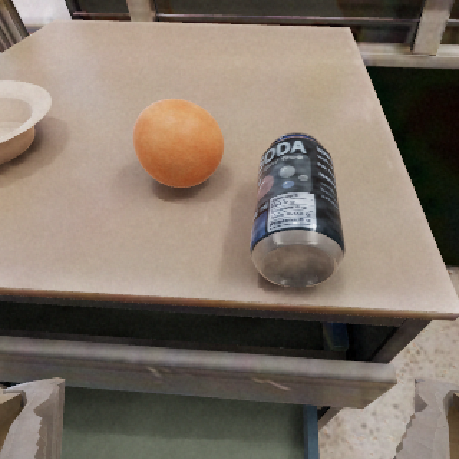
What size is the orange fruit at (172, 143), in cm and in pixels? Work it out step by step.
True span ≈ 7.6 cm
Opposite edges: (133, 143), (223, 143)
Span in pixels = 223 − 133 = 90 px
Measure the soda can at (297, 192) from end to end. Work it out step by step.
True span ≈ 12.4 cm
Opposite edges: (297, 131), (297, 286)
Span in pixels = 286 − 131 = 155 px
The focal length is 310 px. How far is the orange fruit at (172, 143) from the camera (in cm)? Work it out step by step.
Depth = focal length × true span / span in pixels = 310 × 7.6 / 90 = 26.2 cm
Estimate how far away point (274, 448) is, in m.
0.535
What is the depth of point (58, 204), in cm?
28.7
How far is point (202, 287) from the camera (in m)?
0.231
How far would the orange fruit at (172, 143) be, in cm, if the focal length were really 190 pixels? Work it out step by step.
Depth = focal length × true span / span in pixels = 190 × 7.6 / 90 = 16.0 cm
